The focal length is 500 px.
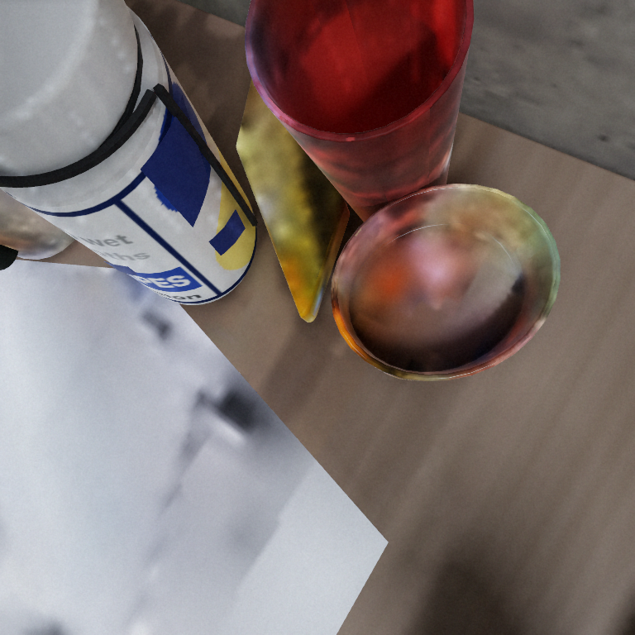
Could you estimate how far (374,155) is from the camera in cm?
17.1

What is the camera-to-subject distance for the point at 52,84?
152mm

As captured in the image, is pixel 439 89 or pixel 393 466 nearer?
pixel 439 89

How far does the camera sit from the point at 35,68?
0.15 meters

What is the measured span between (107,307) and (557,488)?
0.30 metres

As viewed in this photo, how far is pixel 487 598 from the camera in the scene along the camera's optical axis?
258 mm

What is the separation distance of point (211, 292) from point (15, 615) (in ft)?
0.79

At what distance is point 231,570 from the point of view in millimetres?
289

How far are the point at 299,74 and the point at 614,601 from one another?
293mm

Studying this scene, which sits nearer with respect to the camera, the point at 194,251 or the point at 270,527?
the point at 194,251

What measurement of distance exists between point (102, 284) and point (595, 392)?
314mm

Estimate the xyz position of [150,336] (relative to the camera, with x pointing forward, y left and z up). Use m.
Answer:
(0.327, 0.110, -0.012)

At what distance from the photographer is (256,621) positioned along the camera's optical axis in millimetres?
281

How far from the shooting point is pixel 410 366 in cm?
22.7

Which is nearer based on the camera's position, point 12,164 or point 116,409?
point 12,164

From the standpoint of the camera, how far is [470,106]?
30.8 cm

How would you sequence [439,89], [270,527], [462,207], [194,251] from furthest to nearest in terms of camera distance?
[270,527], [194,251], [462,207], [439,89]

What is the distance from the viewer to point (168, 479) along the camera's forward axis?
307 mm

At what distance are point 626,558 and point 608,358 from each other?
0.328 feet

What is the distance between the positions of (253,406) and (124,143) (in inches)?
6.74

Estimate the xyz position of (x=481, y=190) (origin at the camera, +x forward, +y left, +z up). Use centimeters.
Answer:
(21.0, -7.0, 5.4)

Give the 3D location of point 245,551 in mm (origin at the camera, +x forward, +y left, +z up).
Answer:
(289, 42, -136)

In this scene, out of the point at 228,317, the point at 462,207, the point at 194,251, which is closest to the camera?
the point at 462,207
